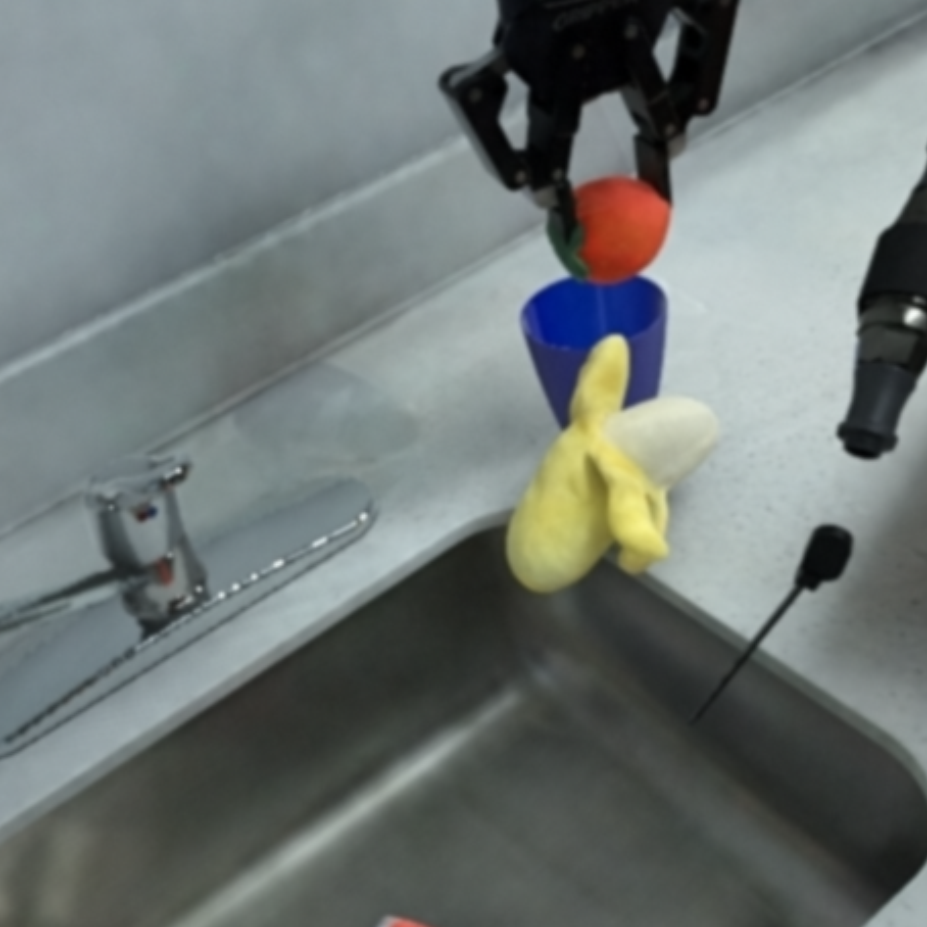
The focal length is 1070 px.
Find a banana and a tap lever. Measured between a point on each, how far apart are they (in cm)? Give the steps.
Banana: at (584, 497), depth ≈ 51.7 cm
Tap lever: at (125, 497), depth ≈ 49.9 cm
Gap across the image ≈ 21.7 cm
Depth gap = 51.7 - 49.9 = 1.8 cm
Total distance = sqrt(gap across the image^2 + depth gap^2) = sqrt(21.7^2 + 1.8^2) = 21.8 cm
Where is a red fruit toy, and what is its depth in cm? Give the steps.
Location: (623, 229)
Edges: (567, 270), (651, 186)
Apparent size = sqrt((651 - 567)^2 + (270 - 186)^2) = 119 px
True size ≈ 5.6 cm
Depth = focal length * true size / apparent size = 1070 * 5.6 / 119 = 50.4 cm
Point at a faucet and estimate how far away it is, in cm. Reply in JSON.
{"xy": [11, 695], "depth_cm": 54.1}
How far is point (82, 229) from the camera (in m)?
0.65
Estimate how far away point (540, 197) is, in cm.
51.0
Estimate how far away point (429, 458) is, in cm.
63.2
